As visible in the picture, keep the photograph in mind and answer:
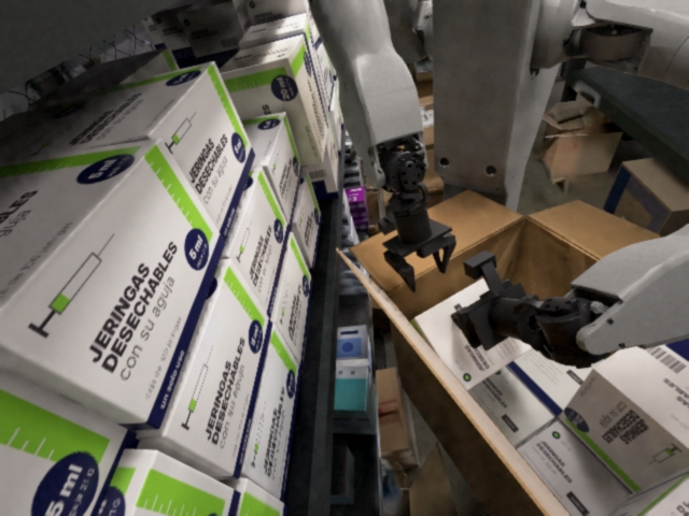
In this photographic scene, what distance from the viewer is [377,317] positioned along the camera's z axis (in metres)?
1.962

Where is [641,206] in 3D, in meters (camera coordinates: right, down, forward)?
(1.584, -0.273, 1.818)

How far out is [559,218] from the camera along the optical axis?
0.771 meters

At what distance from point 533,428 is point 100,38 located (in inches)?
33.80

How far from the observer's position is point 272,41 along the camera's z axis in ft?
2.455

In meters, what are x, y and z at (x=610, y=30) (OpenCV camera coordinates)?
(0.475, -0.406, 0.607)

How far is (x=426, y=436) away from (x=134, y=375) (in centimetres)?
167.9

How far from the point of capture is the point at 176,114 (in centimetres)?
34.1

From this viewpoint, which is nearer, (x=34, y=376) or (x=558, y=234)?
(x=34, y=376)

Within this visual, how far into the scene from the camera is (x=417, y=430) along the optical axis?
165.8 cm

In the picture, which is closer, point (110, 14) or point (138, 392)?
point (110, 14)

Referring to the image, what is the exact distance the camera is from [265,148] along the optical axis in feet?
1.907

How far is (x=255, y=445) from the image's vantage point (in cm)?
41.6

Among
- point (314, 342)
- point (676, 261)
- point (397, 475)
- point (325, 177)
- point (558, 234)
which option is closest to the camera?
point (676, 261)

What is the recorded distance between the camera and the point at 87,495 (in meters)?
0.225

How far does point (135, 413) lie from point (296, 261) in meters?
0.429

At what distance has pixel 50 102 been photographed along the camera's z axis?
0.518 meters

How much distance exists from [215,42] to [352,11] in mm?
625

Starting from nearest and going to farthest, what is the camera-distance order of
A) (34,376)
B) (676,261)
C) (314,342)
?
(34,376) → (676,261) → (314,342)

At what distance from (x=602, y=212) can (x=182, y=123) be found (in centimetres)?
89.2

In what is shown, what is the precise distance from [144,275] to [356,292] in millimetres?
1186

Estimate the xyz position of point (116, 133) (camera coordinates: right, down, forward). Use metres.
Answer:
(-0.214, -0.117, 0.319)
